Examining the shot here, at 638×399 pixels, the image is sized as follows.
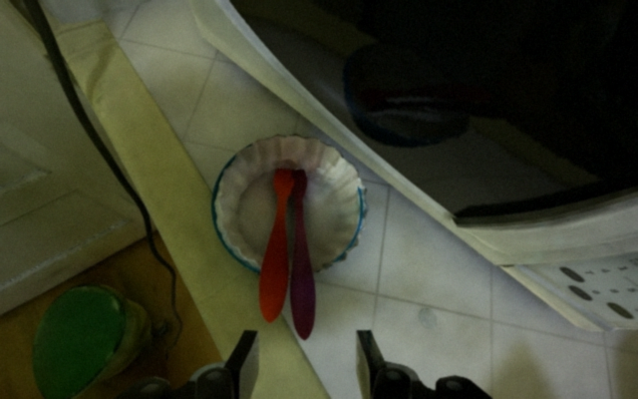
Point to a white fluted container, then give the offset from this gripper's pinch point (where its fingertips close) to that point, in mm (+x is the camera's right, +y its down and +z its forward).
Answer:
(234, 205), offset (-67, -68, 109)

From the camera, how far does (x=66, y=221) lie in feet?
2.76

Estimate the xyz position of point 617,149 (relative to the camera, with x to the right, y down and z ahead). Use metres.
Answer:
(0.125, -0.021, 0.129)

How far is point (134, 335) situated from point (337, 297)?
0.94m

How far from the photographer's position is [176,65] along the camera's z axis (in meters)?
0.34

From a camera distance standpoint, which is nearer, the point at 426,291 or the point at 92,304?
the point at 426,291

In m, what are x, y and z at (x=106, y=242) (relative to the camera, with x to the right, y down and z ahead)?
(-0.711, 0.145, 1.028)

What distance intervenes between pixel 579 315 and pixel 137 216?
1.11 m

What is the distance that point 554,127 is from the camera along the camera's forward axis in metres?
0.14

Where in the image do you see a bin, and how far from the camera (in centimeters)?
(78,344), 82.9 centimeters

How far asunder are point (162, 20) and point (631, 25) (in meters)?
0.42

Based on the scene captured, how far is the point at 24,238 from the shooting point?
0.80 metres

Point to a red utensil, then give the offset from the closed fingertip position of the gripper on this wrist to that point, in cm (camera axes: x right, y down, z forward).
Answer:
[271, 302], offset (-2.7, -0.4, 5.3)

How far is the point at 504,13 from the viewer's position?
126mm

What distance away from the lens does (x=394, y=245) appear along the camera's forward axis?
0.966 ft

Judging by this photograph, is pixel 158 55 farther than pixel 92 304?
No

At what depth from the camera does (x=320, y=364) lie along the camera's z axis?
0.25 meters

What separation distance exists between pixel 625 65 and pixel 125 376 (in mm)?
1327

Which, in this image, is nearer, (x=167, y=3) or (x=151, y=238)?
(x=167, y=3)

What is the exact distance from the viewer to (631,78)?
0.369 ft

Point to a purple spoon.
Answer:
[306, 295]
